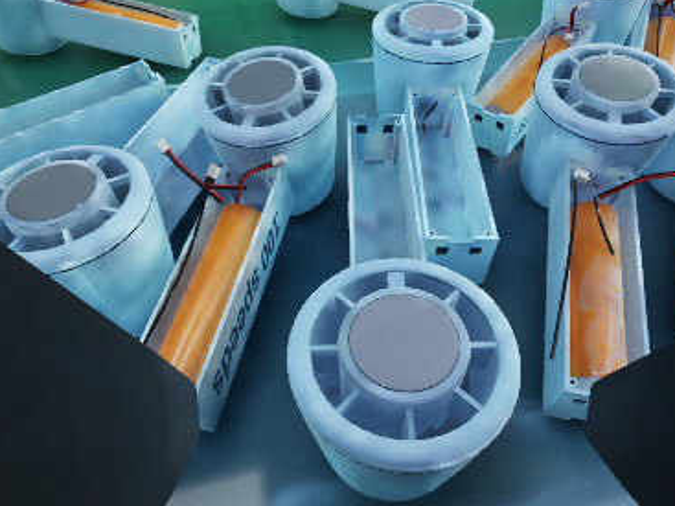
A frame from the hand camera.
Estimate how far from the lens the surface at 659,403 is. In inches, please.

3 in

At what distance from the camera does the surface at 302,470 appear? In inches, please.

6 in

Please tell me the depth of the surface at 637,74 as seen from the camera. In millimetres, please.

191 mm

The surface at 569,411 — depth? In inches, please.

6 in

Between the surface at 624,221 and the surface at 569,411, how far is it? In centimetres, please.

8 cm

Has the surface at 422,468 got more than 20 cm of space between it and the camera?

No

